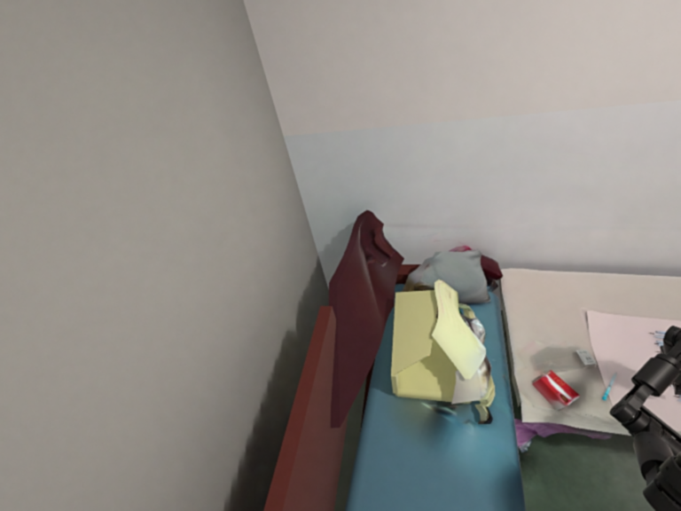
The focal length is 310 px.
- Judging by depth only, is the red package at column 556, row 396 nearer to the viewer than the spot at pixel column 283, row 475?
- no
- The pale yellow box at column 421, row 365 to the red package at column 556, row 396, how far? Reply in plain English.
- The pale yellow box at column 421, row 365 and the red package at column 556, row 396 sit about 1.8 feet from each other.
- Please report the distance between the lens and the pale yellow box at column 421, row 365. Reply in plain English.
- The pale yellow box at column 421, row 365 is at a depth of 4.8 feet.
- What is the distance between the camera and the spot at pixel column 277, row 327? Reply in plain English.
- From where the picture was taken, the spot at pixel column 277, row 327 is about 5.1 feet away.
- Range to the spot at pixel column 274, row 357? Reply in plain English.
- The depth of the spot at pixel column 274, row 357 is 5.0 feet.
- Who's closer to the camera, the spot at pixel column 653, row 452 or the spot at pixel column 182, row 479? Reply in plain English.
- Out of the spot at pixel column 653, row 452 and the spot at pixel column 182, row 479, closest to the camera is the spot at pixel column 653, row 452.
- Who's closer to the camera, the spot at pixel column 176, row 256 or the spot at pixel column 614, row 369? Reply in plain English.
- Of the spot at pixel column 614, row 369 and the spot at pixel column 176, row 256, the one nearer the lens is the spot at pixel column 176, row 256.
